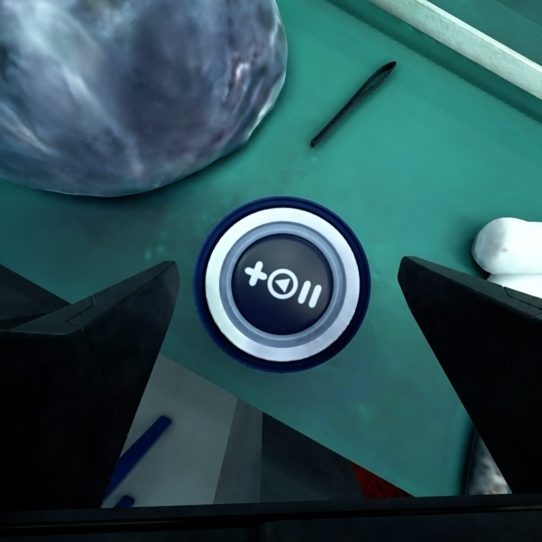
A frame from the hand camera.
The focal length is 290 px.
Is it more than 60 millimeters from the camera to the dark blue cylinder at x=312, y=279? Yes or no?
Answer: yes
Is it more than 330 millimeters from the camera to pixel x=380, y=95? Yes or no?
Answer: no
Is it more than 100 millimeters from the camera to pixel x=482, y=313? Yes or no?
Answer: no
